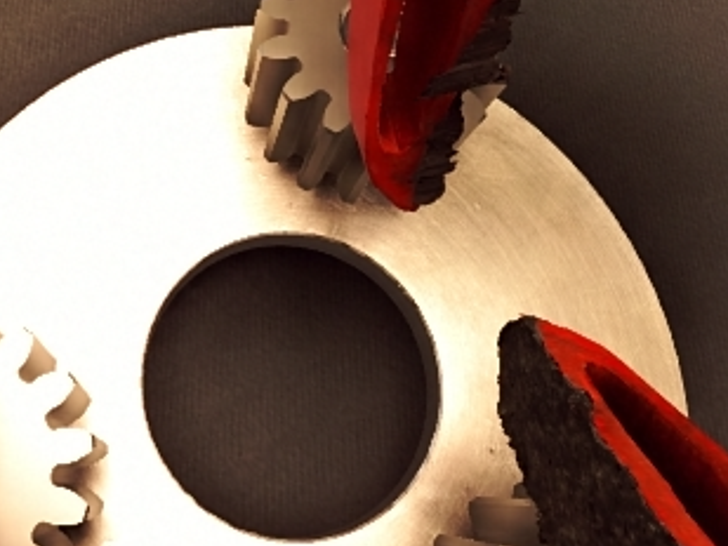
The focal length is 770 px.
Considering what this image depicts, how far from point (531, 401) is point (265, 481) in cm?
6.4

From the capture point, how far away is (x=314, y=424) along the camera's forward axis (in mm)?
138

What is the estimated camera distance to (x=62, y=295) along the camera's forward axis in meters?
0.12

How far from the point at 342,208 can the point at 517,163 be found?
0.117 ft

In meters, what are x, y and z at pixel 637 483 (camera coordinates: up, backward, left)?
(-0.016, -0.068, -0.021)

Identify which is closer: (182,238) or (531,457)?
(531,457)

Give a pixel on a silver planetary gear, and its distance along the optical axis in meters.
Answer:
(22, 410), 0.096 meters

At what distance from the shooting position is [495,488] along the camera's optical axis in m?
0.14

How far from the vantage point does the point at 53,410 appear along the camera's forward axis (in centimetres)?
9.9

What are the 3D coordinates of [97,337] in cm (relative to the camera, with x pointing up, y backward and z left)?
(-1.1, -12.5, 4.5)

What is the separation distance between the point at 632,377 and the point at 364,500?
0.07 m

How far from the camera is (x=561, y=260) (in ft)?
0.49

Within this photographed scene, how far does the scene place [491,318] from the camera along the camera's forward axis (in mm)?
143

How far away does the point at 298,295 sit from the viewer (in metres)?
0.14

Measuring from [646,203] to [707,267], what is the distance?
0.054ft

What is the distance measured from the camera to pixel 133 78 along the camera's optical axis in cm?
13.8
